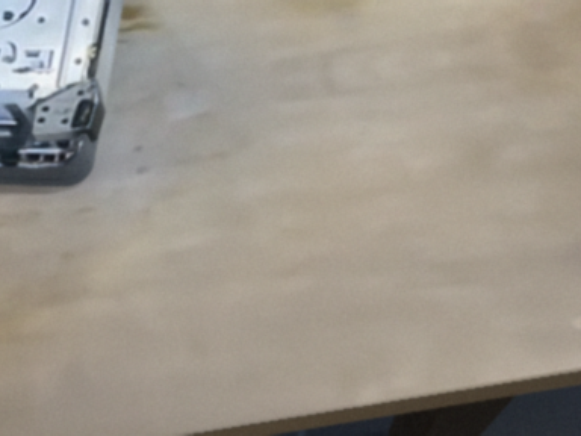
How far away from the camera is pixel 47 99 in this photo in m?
0.333

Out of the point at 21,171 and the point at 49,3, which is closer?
the point at 21,171

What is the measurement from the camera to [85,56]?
0.347 meters

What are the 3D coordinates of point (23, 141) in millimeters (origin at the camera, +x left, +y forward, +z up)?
(100, 328, 29)

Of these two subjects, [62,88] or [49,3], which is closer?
[62,88]

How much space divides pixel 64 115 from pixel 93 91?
0.57 inches

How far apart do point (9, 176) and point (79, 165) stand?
2.7cm

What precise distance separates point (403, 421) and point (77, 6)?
59.1 centimetres

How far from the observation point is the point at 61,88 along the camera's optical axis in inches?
13.18

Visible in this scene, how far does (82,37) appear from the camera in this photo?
35.0 centimetres

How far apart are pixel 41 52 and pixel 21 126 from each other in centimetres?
3.9

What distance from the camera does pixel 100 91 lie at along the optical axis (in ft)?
1.110

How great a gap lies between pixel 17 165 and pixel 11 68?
0.148 feet

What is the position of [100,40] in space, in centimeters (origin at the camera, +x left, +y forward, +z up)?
(7.5, 34.7, 7.0)

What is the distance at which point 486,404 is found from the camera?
2.105 feet

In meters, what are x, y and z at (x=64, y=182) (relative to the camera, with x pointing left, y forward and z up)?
(0.086, 0.335, 0.014)

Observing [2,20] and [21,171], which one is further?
[2,20]

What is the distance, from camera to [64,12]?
1.167 feet

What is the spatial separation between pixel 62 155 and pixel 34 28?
0.061 metres

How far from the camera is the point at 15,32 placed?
35.2cm

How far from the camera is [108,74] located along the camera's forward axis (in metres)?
0.355
